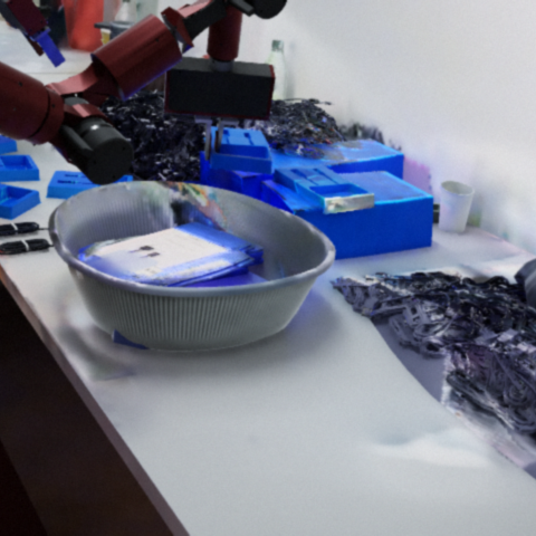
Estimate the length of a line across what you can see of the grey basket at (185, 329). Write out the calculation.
Real size ≈ 31.7 cm
Edges: (68, 266), (330, 266)
Size in pixels = 330 - 68 = 262 px
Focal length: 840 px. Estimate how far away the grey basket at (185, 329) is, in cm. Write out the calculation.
Distance = focal length × real size / size in pixels = 840 × 31.7 / 262 = 101.6 cm
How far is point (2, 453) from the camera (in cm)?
151.4
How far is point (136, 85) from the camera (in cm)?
107.4
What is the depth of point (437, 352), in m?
1.054
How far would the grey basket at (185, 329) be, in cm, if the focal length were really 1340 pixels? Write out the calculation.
Distance = focal length × real size / size in pixels = 1340 × 31.7 / 262 = 162.1 cm
